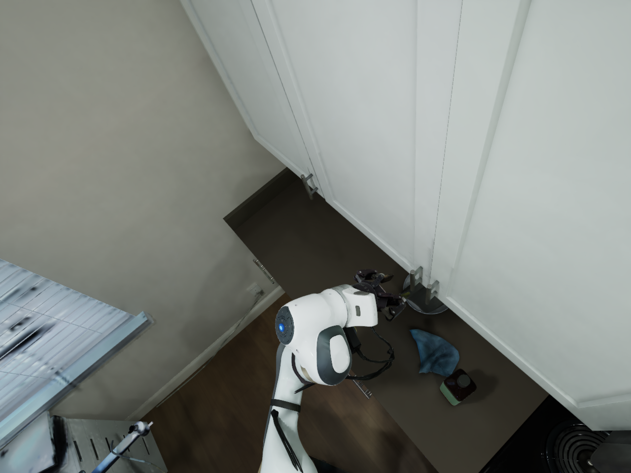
Question: Now determine: the point at x=473, y=118 or the bottle at x=454, y=392, which is farther from the camera? Answer in a sentence.
Answer: That would be the bottle at x=454, y=392.

Question: What's the distance from my viewpoint to the blue towel at x=438, y=362? Roughly is fine. Answer in a sentence.
Answer: It's roughly 129 cm from the lens.

Question: does the point at x=330, y=8 sit closer to the lens than the point at x=391, y=244 does
Answer: yes

